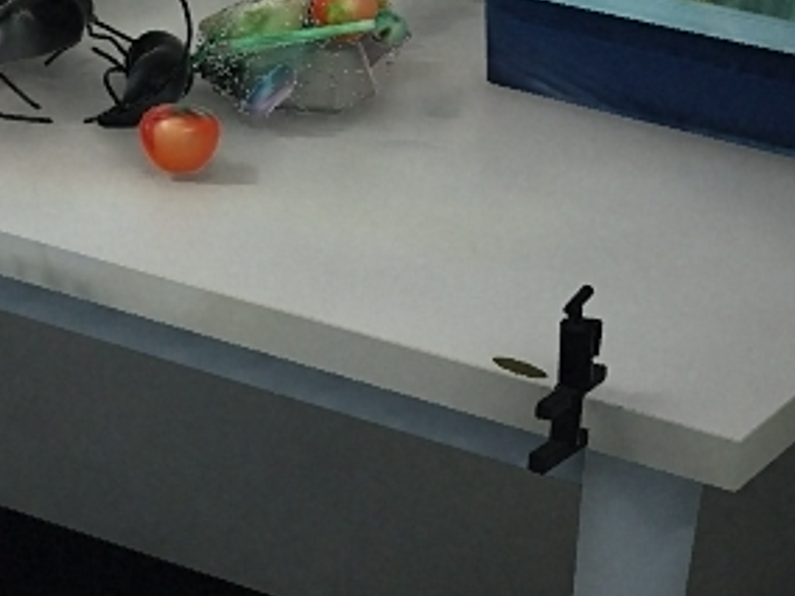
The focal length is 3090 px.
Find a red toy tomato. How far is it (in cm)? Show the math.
Pixel: (163, 132)
Endpoints: (139, 138), (217, 138)
Size in pixels = 217 - 139 = 78 px
Actual size ≈ 5.4 cm
Depth = focal length × actual size / size in pixels = 3090 × 5.4 / 78 = 213.9 cm
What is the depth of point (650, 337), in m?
1.91
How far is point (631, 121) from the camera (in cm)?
234.6
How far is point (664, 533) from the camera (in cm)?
183.4
